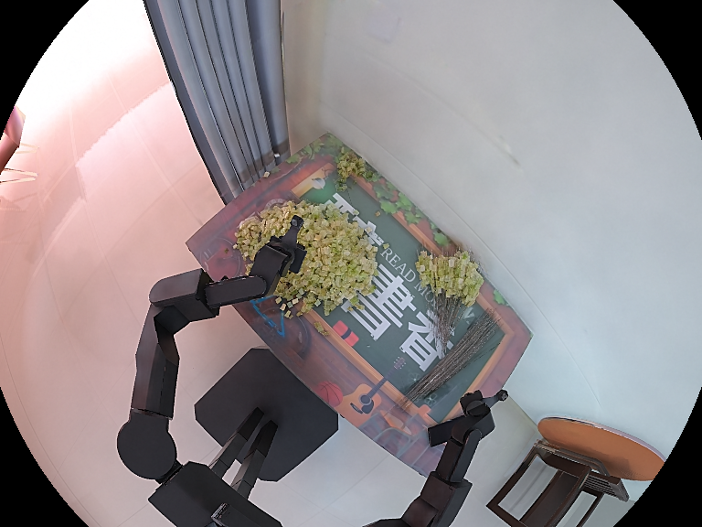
distance the surface at 275,419 and the surface at 141,365
(A) 367cm
(B) 182cm
(C) 90cm
Answer:
C
distance the surface at 498,364 and the surface at 175,153
(A) 1131cm
(B) 416cm
(C) 686cm
(D) 252cm
Answer:
D
distance the surface at 271,158 and the surface at 360,156
(A) 47cm
(B) 24cm
Answer:
A
For this image, determine the depth of the surface at 498,364.
(A) 21cm
(B) 41cm
(C) 80cm
Answer:
C
In terms of depth, which comes first from the camera: the surface at 360,156 or the surface at 175,153?
(A) the surface at 175,153
(B) the surface at 360,156
Answer:
B
